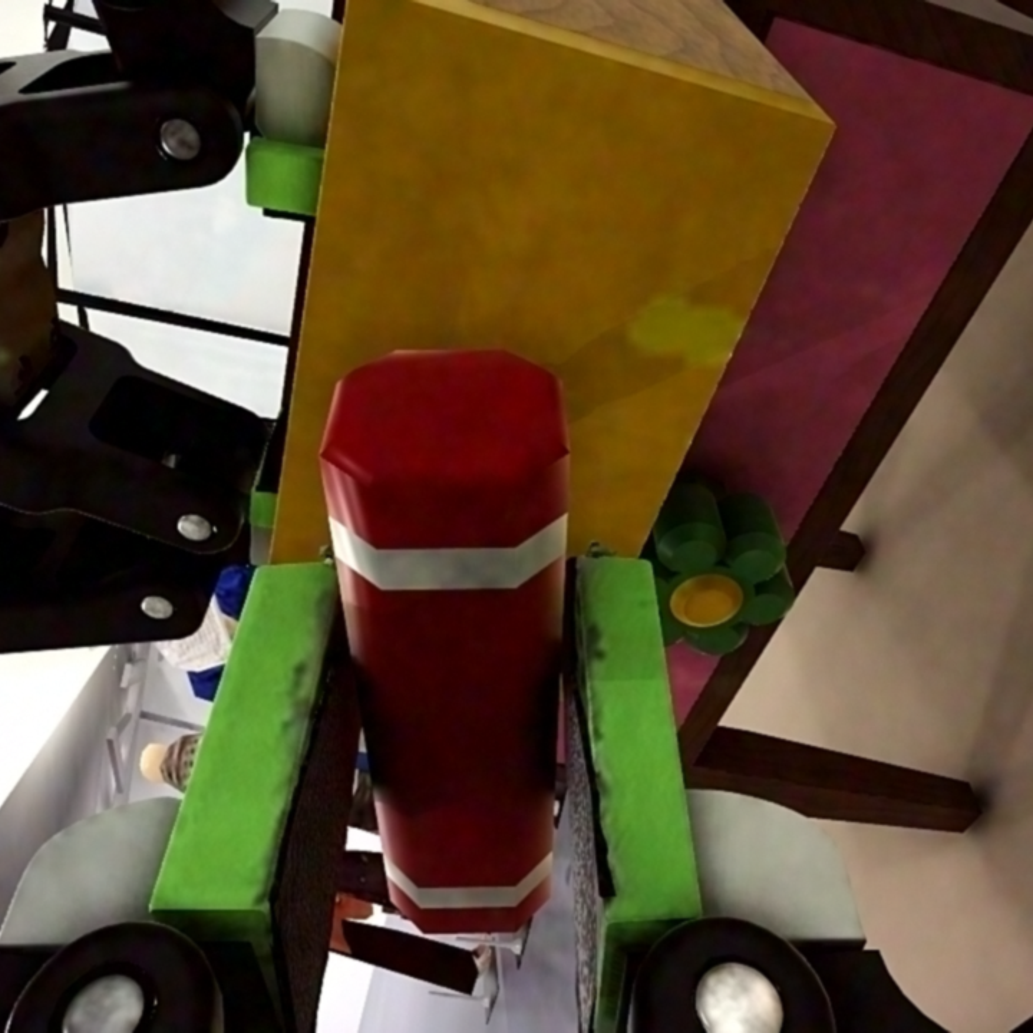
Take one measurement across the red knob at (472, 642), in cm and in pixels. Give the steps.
Real span ≈ 1.8 cm
Opposite edges: (348, 642), (562, 642)
Span in the image = 562 − 348 = 214 px
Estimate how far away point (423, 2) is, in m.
0.09
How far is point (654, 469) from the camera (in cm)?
12.7
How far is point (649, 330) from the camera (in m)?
0.11
